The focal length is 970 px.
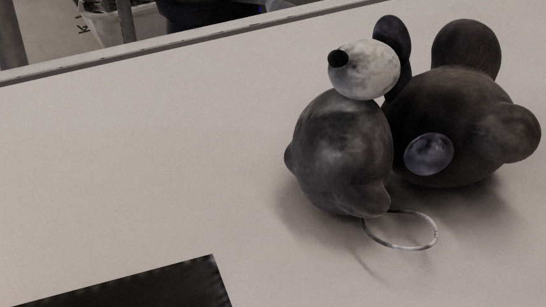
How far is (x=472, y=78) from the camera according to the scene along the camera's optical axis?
0.252 metres

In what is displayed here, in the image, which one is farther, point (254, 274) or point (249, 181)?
point (249, 181)

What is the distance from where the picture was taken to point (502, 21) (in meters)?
0.356

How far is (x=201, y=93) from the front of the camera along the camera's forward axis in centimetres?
33.0

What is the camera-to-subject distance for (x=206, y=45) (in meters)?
0.363

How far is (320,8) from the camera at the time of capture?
1.245 feet

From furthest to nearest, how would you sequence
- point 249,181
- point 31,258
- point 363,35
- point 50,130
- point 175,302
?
point 363,35
point 50,130
point 249,181
point 31,258
point 175,302

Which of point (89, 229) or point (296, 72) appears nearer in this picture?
point (89, 229)

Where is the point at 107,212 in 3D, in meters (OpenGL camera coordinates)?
(-0.046, -0.016, -0.273)

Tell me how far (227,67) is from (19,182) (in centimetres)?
8.9

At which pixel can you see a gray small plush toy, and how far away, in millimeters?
(447,136), 246 millimeters

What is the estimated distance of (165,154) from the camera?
29.7cm

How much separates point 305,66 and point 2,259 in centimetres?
13.0

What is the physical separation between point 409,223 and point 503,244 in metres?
0.025

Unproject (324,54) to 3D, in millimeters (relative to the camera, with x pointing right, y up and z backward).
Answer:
(18, 35, -346)

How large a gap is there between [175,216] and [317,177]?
4.4cm

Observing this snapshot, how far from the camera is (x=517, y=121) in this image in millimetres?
236

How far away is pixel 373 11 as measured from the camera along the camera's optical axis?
37.5 centimetres
